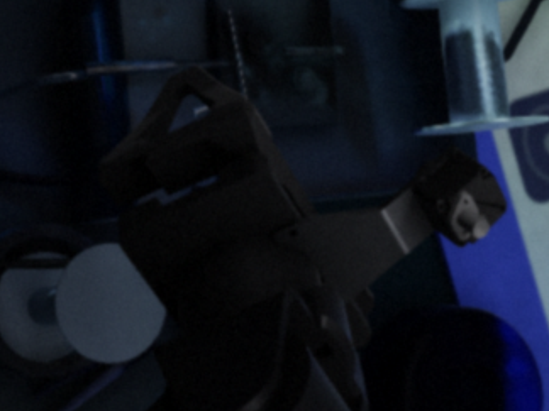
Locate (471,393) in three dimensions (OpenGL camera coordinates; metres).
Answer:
(0.111, -0.105, -0.995)

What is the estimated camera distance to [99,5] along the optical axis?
2.875 feet

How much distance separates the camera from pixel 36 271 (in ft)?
2.966

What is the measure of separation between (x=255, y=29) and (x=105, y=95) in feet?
0.263

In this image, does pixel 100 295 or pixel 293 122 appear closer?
pixel 100 295

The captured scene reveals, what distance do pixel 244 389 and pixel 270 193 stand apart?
0.310ft

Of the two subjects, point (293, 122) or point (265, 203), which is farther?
point (293, 122)

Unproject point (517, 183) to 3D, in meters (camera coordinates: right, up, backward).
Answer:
(0.143, 0.013, -1.045)

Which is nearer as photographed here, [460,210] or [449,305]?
[460,210]

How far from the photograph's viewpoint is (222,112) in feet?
2.235

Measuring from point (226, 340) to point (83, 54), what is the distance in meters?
0.308

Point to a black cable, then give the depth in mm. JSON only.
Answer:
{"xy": [529, 16], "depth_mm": 1042}

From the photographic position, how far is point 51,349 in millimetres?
905

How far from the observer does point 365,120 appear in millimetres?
914

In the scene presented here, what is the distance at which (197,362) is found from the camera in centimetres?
62.6

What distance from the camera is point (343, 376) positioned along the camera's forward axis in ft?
2.182

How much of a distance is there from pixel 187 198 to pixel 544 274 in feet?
1.400

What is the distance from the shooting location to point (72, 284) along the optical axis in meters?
0.820
